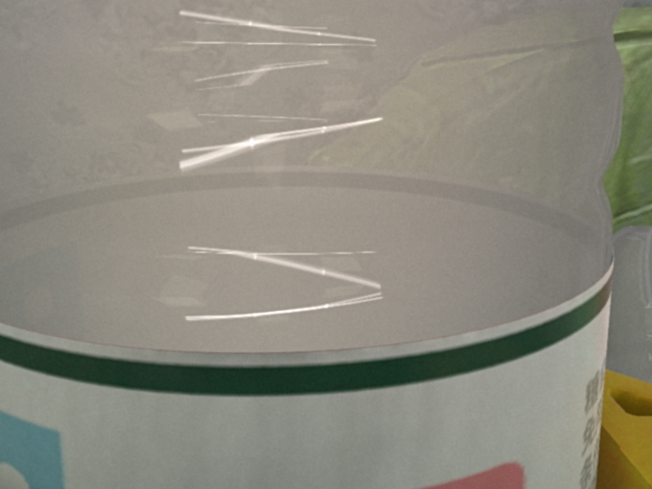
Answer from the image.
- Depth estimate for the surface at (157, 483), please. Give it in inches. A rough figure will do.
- 2 inches
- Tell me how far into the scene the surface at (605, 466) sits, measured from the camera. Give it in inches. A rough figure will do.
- 3 inches
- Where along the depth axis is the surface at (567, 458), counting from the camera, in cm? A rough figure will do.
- 6 centimetres
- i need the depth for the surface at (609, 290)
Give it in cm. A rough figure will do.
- 7 centimetres
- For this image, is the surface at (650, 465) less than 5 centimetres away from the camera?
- No
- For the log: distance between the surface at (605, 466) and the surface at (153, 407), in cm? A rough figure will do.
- 5 centimetres
